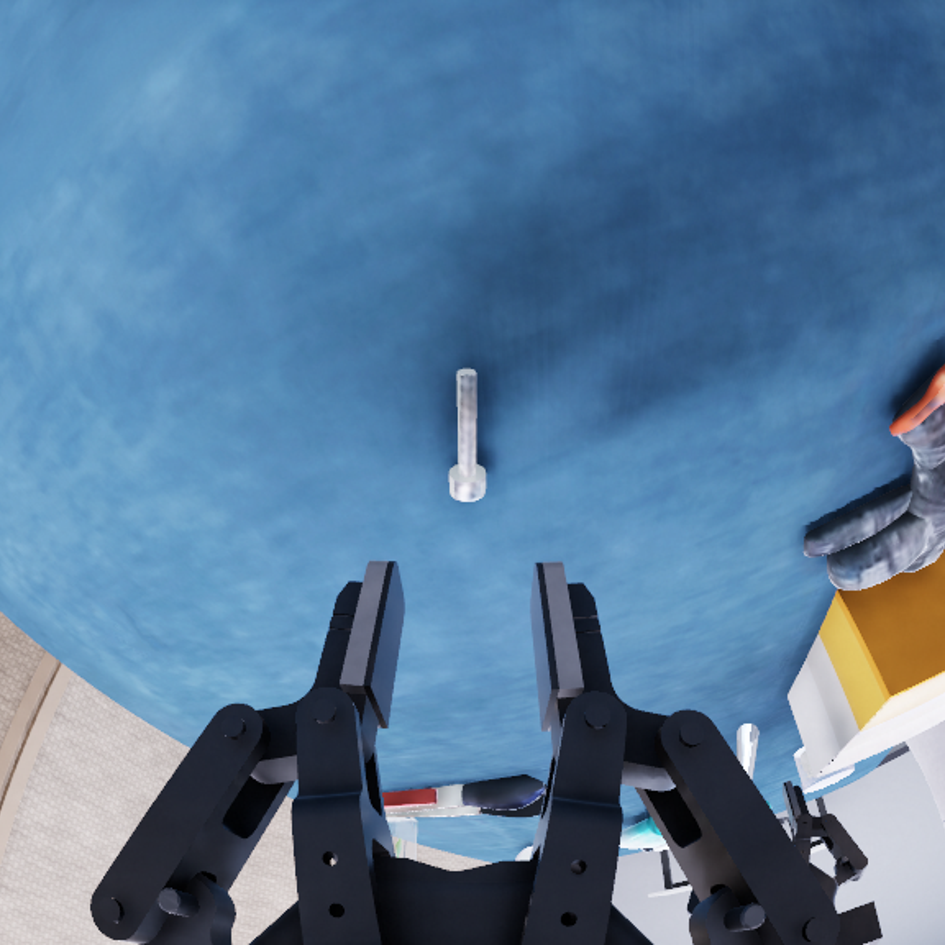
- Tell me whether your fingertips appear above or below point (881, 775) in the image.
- The fingertips appear above point (881, 775) in the image.
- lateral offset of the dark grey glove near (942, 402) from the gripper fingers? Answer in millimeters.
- For the dark grey glove near (942, 402): 168mm right.
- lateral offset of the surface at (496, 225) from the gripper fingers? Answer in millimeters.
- For the surface at (496, 225): 8mm right.
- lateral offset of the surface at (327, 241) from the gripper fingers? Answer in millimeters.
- For the surface at (327, 241): 37mm left.
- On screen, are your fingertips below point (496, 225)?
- Yes.
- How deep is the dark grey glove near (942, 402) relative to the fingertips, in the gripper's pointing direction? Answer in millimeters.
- 35mm or so.
